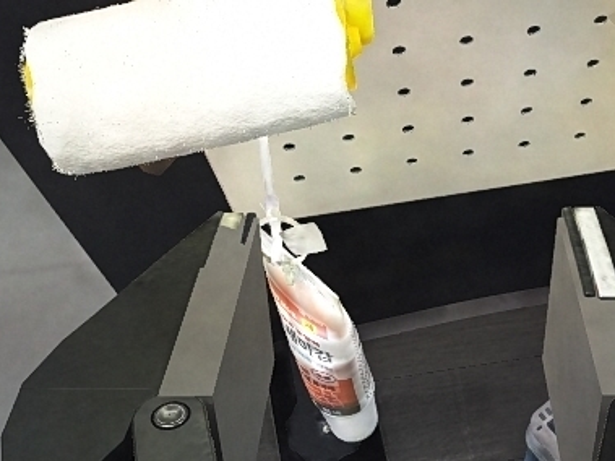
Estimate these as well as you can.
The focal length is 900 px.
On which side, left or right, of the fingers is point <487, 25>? Right.
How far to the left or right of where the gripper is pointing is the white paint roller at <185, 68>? 6 cm to the left to line up with the white paint roller at <185, 68>.
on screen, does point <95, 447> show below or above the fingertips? In the shot, point <95, 447> is below the fingertips.
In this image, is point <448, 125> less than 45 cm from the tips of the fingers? Yep
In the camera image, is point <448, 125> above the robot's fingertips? Yep.
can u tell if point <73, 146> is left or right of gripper Left, that's it.
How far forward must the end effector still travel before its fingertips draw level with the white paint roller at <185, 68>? The white paint roller at <185, 68> is 10 cm ahead.
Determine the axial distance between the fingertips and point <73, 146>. 10 cm or so.
